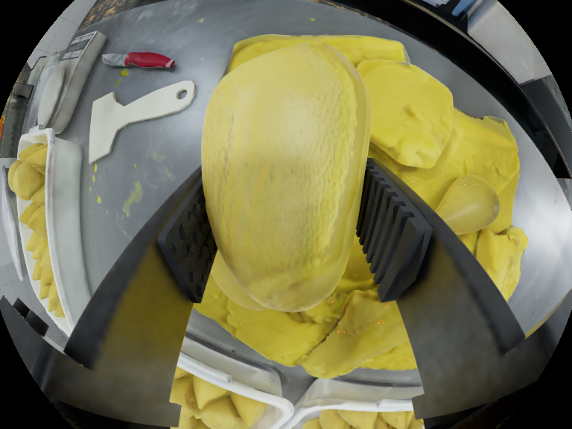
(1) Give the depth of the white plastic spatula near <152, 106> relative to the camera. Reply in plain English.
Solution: Somewhere near 0.192 m.
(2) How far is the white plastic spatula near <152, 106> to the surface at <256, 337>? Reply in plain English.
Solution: approx 0.292 m
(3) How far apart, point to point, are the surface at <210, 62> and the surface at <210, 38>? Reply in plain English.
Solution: It's about 0.041 m.
